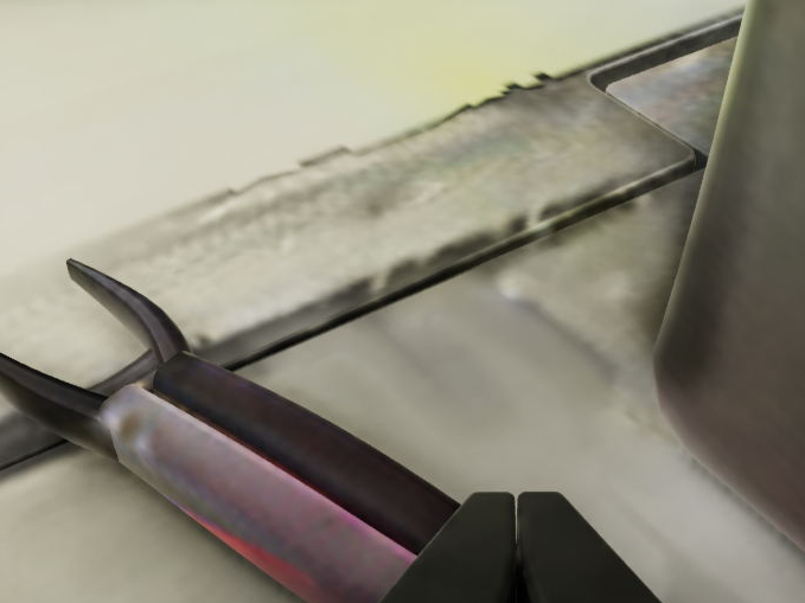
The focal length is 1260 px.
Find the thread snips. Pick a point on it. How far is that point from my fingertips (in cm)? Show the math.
Where the fingertips would meet: pixel (513, 540), depth ≈ 12.2 cm
Thread snips: pixel (230, 436), depth ≈ 14.5 cm
Ahead = object depth - fingertip depth = 14.5 - 12.2 = 2.3 cm
Right of the fingertips ≈ -3.2 cm
Down from the fingertips ≈ -0.9 cm
Distance = √(ahead² + right² + down²) = √(2.3² + (-3.2)² + (-0.9)²) = 4.0 cm
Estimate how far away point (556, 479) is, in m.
0.152
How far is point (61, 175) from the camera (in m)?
0.201
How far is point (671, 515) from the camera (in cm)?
14.8
